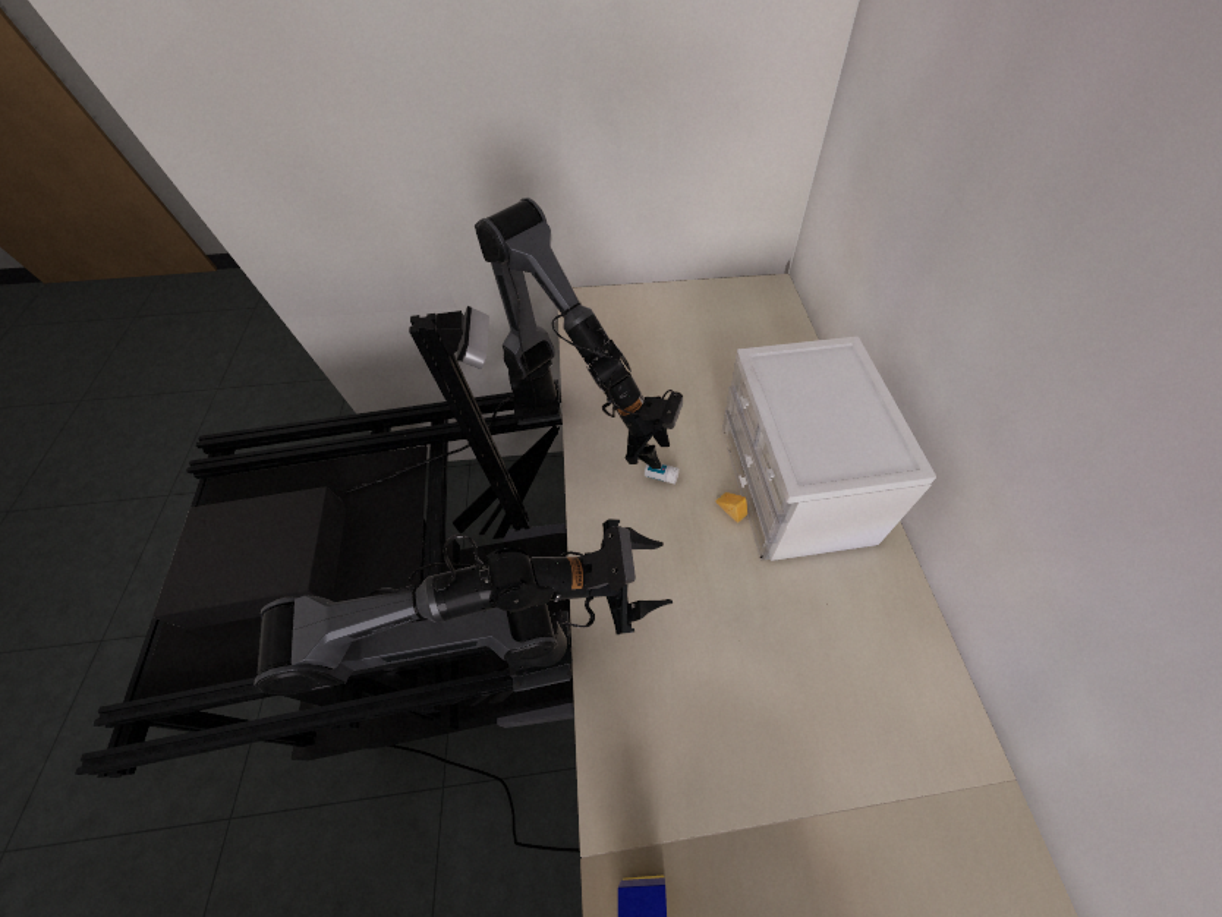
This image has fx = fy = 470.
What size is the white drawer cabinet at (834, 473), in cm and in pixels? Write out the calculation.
True span ~ 41.6 cm
Opposite edges: (795, 343), (857, 547)
Apparent span = sqrt((857 - 795)**2 + (547 - 343)**2) = 213 px
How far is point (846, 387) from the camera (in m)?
0.866
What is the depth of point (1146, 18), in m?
0.473
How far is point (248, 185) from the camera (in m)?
1.086
